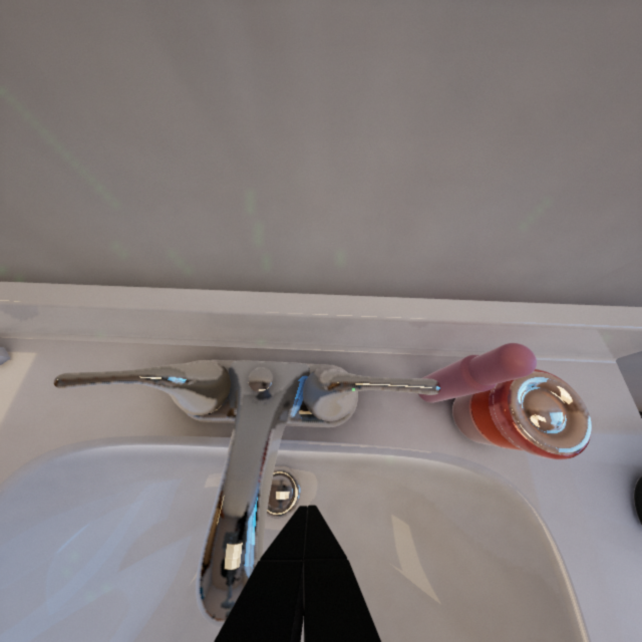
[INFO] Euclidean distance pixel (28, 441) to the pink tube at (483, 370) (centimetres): 33.5
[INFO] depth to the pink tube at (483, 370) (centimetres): 13.2
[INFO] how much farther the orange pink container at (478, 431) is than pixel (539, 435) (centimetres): 3.8
